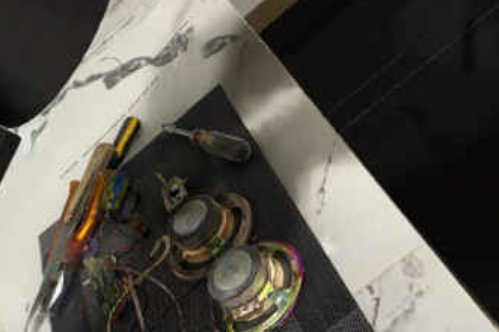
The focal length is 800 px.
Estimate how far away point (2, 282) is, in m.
0.898
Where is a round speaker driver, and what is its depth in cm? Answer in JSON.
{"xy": [238, 281], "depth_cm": 60.6}
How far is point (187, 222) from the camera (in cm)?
69.1
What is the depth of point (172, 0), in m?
1.071
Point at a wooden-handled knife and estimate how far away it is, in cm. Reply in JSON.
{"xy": [83, 192], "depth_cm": 84.6}
